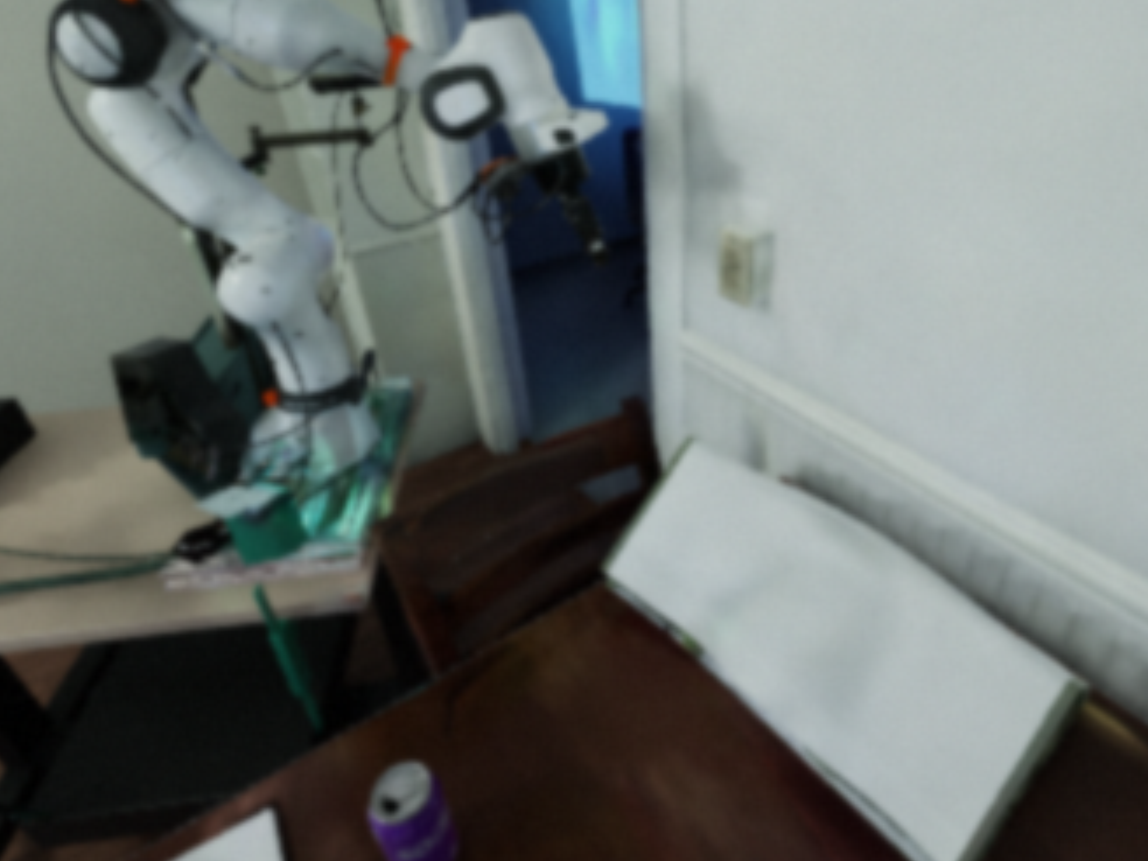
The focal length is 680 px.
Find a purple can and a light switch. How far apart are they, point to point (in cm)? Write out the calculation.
Purple can: at (418, 838), depth ≈ 62.5 cm
Light switch: at (740, 281), depth ≈ 105.5 cm
Difference across the image ≈ 67.2 cm
Depth difference = 105.5 − 62.5 = 43.0 cm
Total distance = √(difference across the image² + depth difference²) = √(67.2² + 43.0²) = 79.8 cm
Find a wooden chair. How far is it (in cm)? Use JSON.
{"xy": [589, 446], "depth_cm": 102.7}
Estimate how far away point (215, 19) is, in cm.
80.1
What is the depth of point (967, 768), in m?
0.646
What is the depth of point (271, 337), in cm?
101.0
